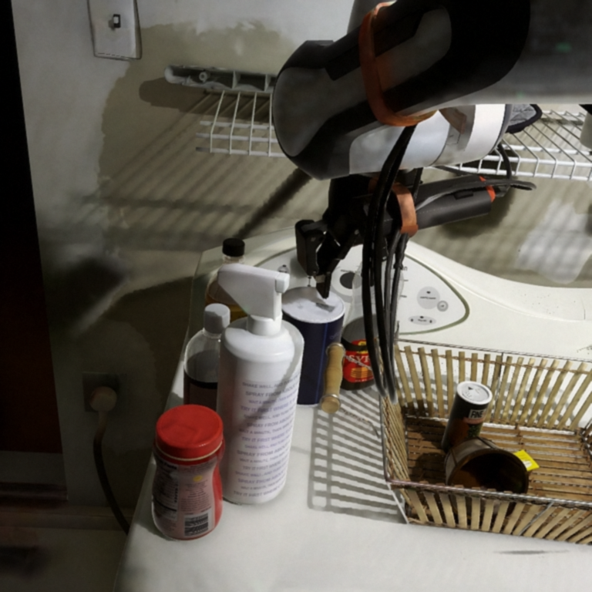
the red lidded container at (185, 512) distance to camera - 65.5cm.
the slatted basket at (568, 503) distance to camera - 65.0cm.
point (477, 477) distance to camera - 76.7cm.
